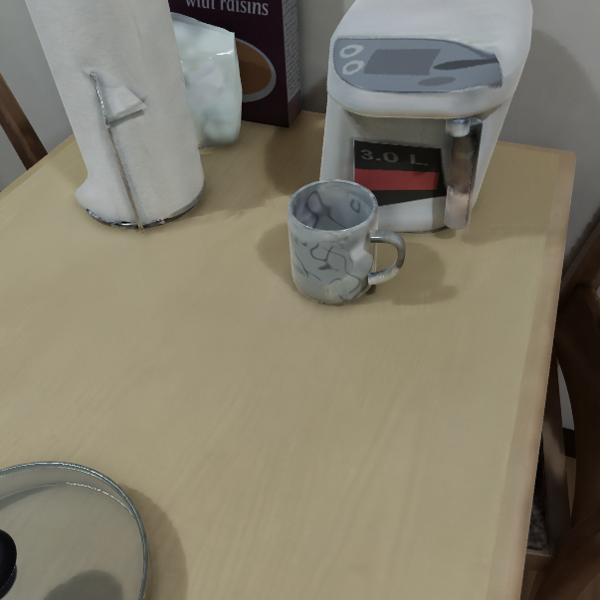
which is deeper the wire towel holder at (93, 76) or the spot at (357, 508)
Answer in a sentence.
Checking the wire towel holder at (93, 76) against the spot at (357, 508), the farther from the camera turns out to be the wire towel holder at (93, 76).

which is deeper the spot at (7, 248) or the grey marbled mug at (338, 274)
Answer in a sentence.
Checking the spot at (7, 248) against the grey marbled mug at (338, 274), the farther from the camera turns out to be the spot at (7, 248).

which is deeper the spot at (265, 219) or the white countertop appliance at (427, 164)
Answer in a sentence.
Checking the spot at (265, 219) against the white countertop appliance at (427, 164), the farther from the camera turns out to be the spot at (265, 219).

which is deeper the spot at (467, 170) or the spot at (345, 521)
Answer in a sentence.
Checking the spot at (467, 170) against the spot at (345, 521), the farther from the camera turns out to be the spot at (467, 170).

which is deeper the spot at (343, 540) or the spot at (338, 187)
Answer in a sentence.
Checking the spot at (343, 540) against the spot at (338, 187), the farther from the camera turns out to be the spot at (338, 187).

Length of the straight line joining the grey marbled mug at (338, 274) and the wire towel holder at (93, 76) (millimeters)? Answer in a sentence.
The wire towel holder at (93, 76) lies at a distance from the grey marbled mug at (338, 274) of about 327 mm.

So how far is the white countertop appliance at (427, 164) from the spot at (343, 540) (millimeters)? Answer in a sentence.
Going straight from the white countertop appliance at (427, 164) to the spot at (343, 540) covers 421 mm.

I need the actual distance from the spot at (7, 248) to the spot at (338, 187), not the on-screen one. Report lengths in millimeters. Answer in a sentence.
Measured in 3D, the distance from the spot at (7, 248) to the spot at (338, 187) is 428 mm.

